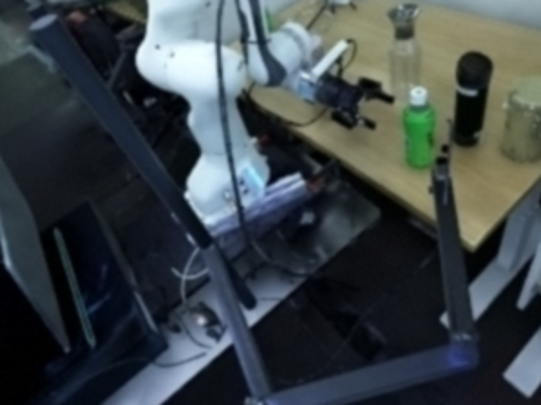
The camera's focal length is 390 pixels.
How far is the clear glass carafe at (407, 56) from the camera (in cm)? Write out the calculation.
Real span ~ 8.8 cm
Endpoints: (387, 57), (423, 56)
Span in pixels = sqrt((423 - 387)**2 + (57 - 56)**2) = 36 px
Distance from the camera = focal length * real span / span in pixels = 390 * 8.8 / 36 = 95.3 cm
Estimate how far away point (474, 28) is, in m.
1.256
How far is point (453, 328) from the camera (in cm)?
41.8
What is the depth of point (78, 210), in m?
0.998
